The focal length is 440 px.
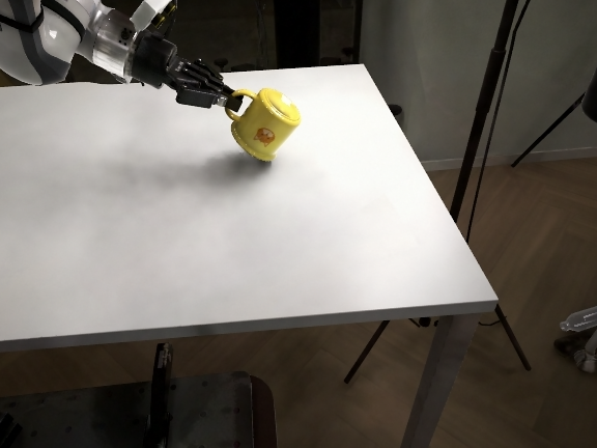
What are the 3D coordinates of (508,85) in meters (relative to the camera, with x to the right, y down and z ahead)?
(0.858, -0.567, 1.814)

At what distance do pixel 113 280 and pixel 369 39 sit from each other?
7.170ft

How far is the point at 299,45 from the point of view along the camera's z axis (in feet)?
6.208

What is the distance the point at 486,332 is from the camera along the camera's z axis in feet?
4.475

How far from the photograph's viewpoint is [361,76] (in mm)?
1088

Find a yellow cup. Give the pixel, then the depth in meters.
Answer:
(263, 134), 0.711 meters

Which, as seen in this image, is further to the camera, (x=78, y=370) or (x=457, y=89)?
(x=457, y=89)

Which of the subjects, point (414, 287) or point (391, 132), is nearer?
point (414, 287)

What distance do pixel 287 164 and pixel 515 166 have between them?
163.5 cm

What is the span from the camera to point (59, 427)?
1.257 ft

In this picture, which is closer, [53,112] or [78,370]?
[53,112]

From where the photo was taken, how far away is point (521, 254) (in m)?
1.616

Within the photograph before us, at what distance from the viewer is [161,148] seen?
0.837 meters

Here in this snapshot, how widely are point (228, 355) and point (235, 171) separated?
74.4cm

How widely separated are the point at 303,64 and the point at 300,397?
55.33 inches

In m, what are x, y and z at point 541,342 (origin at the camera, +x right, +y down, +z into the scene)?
(0.728, 0.356, 1.333)

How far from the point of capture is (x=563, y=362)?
1282 mm

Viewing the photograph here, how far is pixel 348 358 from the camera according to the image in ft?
4.277
